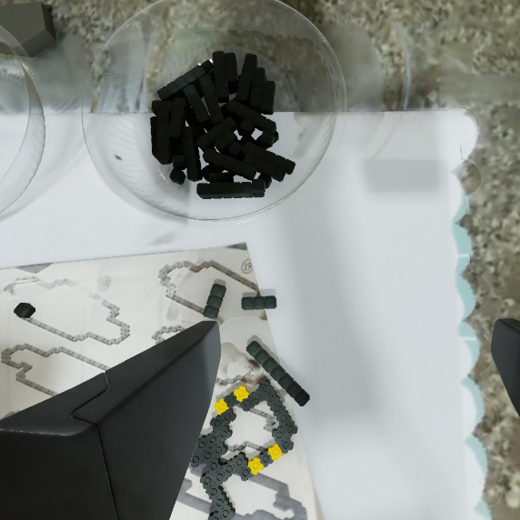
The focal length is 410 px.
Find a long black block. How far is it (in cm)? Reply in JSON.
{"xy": [218, 69], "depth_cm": 29.7}
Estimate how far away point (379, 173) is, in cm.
30.1
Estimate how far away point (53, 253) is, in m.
0.288
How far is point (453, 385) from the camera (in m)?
0.273
